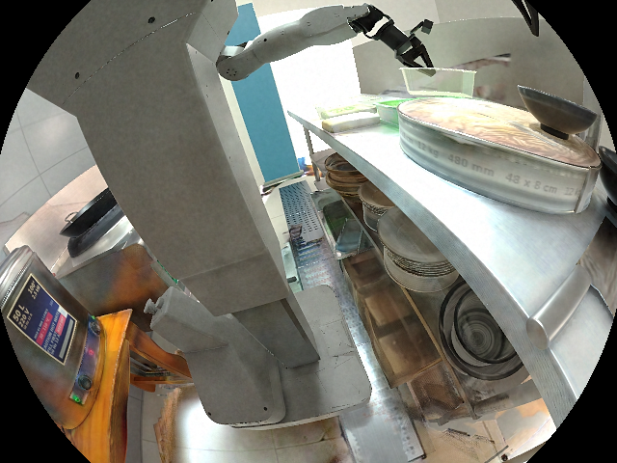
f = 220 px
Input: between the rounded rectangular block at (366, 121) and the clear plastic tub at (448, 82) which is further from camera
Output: The rounded rectangular block
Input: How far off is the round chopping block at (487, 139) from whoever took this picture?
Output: 0.19 metres
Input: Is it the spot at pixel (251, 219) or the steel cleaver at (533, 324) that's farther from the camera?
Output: The spot at pixel (251, 219)
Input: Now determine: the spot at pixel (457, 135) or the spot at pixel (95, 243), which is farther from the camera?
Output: The spot at pixel (95, 243)
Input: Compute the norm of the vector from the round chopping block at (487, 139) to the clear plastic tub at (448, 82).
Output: 0.22 metres
